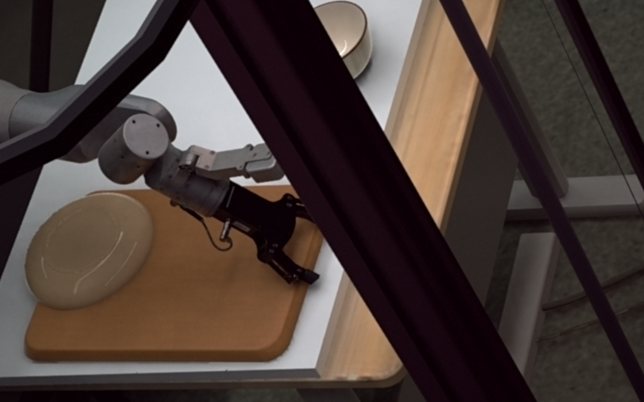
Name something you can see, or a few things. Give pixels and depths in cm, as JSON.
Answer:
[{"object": "beige plate", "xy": [65, 258], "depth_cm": 329.6}]

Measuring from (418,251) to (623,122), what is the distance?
0.521 ft

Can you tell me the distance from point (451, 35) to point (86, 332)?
603mm

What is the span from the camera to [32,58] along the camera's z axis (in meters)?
3.875

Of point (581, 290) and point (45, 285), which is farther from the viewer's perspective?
point (581, 290)

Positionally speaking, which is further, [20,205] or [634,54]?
[634,54]

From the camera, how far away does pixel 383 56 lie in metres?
3.365

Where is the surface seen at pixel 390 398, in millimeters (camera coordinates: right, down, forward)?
(101, 291, 3870)

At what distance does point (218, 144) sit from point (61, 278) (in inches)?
10.86

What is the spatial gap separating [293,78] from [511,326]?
234.1 cm

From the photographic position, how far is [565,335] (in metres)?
3.821

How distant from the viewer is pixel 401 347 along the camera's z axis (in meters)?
1.722

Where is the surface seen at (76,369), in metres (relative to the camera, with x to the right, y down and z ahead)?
(-0.302, 0.207, 3.231)

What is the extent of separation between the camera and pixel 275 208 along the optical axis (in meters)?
3.157

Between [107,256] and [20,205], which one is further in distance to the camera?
[20,205]

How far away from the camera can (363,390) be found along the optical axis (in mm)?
3899

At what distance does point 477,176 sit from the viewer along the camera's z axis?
3.658 meters

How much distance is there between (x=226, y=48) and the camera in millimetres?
1504
